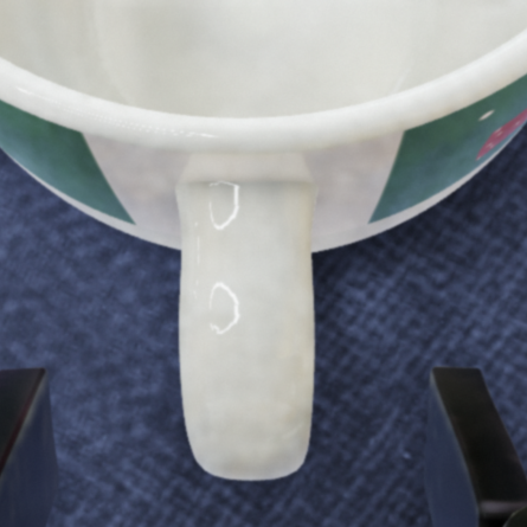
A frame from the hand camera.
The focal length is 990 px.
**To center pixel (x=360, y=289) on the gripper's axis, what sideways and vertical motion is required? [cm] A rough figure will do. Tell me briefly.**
2cm right and 0cm up in the gripper's frame.

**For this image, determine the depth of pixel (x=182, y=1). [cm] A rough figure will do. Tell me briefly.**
20cm or so.

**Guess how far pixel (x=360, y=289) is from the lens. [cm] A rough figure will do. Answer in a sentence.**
It's about 20cm away.

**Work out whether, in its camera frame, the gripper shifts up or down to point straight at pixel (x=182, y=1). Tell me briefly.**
Needs to go up.

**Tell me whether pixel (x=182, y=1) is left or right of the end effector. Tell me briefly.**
Should be left.

